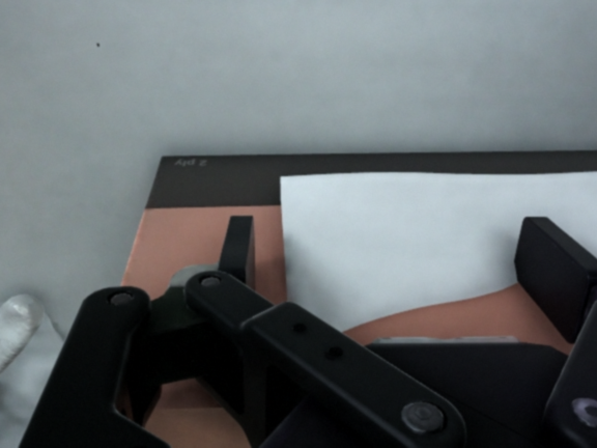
- The scrubber at pixel (16, 333) closer than pixel (529, 143)? Write 1 for yes and 0 for no.
= 0
- Find the depth of pixel (495, 14). Report lengths in cm.
= 18.7
- What's the camera depth reading for pixel (553, 267) (cm)?
= 13.9
